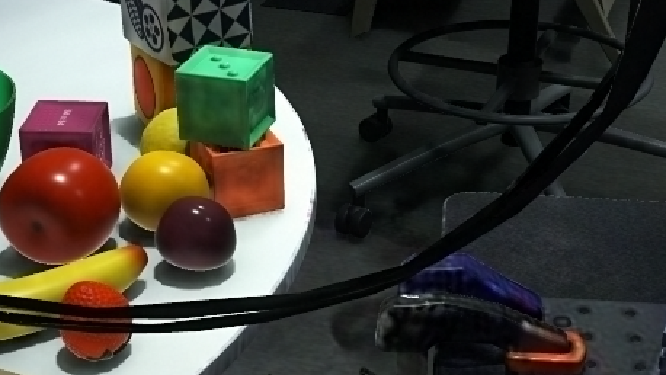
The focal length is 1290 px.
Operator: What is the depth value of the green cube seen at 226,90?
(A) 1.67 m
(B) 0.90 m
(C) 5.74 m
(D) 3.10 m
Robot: B
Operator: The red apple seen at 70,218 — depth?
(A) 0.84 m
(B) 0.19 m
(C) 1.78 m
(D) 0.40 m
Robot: A
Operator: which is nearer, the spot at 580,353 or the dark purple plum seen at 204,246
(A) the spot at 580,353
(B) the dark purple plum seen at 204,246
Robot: A
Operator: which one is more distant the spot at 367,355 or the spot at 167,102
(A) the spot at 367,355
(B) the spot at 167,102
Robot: A
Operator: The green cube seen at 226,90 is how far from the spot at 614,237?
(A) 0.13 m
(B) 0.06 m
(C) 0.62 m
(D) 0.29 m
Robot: D
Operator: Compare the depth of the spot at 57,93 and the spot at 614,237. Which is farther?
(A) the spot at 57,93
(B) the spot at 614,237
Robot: A
